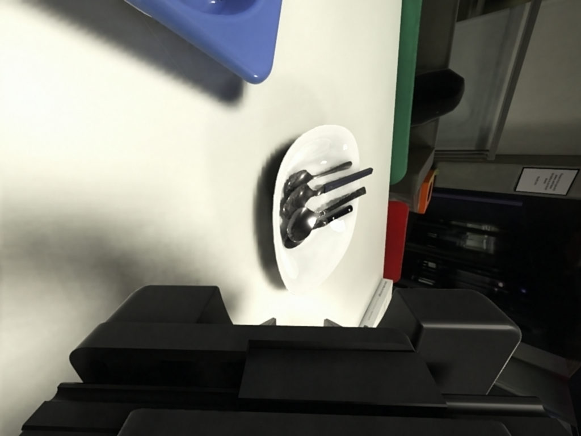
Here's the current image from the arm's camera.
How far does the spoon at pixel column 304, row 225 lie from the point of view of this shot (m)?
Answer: 0.297 metres.
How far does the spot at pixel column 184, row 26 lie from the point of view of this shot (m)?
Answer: 0.111 metres.
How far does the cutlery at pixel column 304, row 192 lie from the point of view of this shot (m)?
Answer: 0.290 metres.
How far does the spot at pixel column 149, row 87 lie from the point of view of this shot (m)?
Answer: 0.142 metres.
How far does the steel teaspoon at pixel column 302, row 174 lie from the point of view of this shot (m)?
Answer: 0.277 metres.
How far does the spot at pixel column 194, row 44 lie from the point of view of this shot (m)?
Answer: 0.120 metres.
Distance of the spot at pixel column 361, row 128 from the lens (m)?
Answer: 0.422 metres.
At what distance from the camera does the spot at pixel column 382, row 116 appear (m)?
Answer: 0.499 metres.
